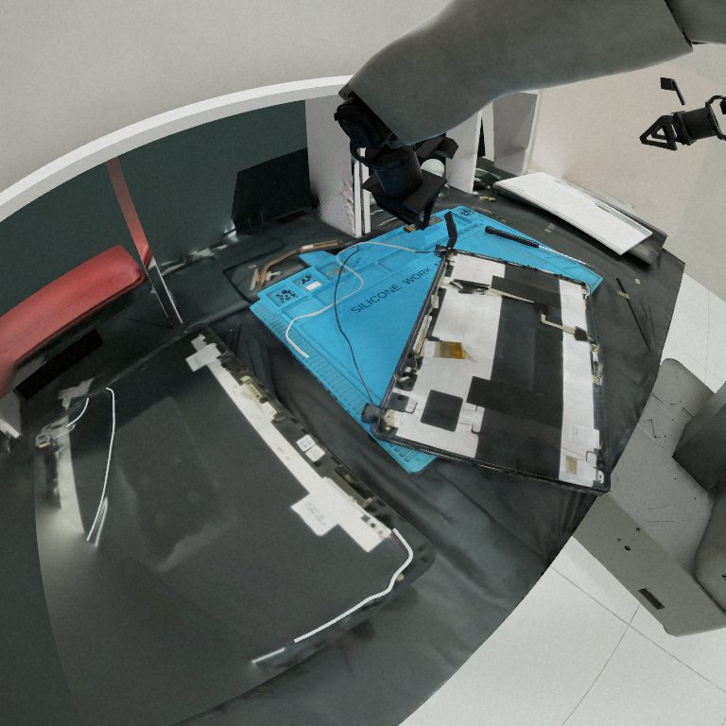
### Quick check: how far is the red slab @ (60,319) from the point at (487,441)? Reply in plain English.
As the crow flies, the red slab @ (60,319) to the point at (487,441) is 46.8 cm.

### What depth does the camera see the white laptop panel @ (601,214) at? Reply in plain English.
The white laptop panel @ (601,214) has a depth from the camera of 59.2 cm.

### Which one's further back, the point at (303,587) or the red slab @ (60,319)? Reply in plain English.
Seen from the camera, of the point at (303,587) and the red slab @ (60,319) the further one is the red slab @ (60,319).

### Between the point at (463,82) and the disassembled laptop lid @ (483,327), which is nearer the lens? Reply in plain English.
Of the disassembled laptop lid @ (483,327) and the point at (463,82), the camera is closer to the point at (463,82).

